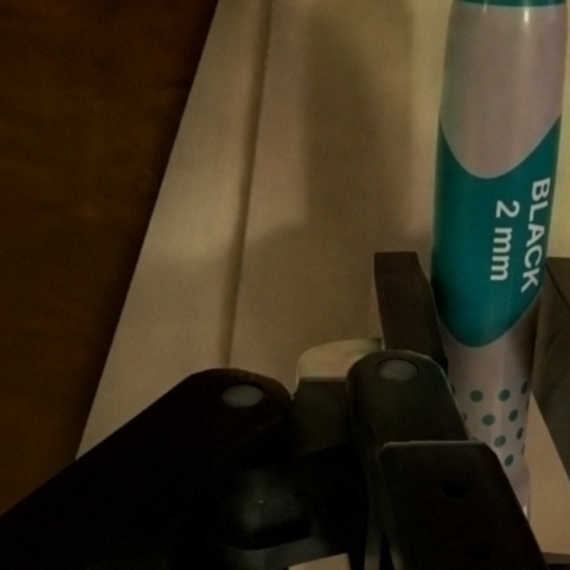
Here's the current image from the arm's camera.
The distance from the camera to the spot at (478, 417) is 0.163 meters.
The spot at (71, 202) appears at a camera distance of 0.208 meters.
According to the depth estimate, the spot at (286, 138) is 0.195 meters from the camera.
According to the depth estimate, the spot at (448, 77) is 0.149 meters from the camera.
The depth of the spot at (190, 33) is 0.197 meters.
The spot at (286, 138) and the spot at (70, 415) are 0.075 meters apart.
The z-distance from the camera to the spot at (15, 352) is 0.220 meters.
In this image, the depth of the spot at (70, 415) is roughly 0.225 meters.
